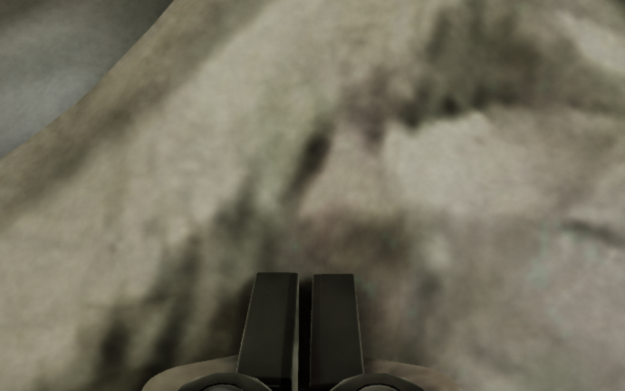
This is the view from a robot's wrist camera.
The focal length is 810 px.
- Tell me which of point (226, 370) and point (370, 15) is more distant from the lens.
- Point (370, 15) is deeper.
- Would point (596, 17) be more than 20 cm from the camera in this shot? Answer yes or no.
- No
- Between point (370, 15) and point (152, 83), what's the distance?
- Approximately 4.2 cm.
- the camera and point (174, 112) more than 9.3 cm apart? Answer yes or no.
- Yes
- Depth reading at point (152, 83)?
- Roughly 14.5 cm.
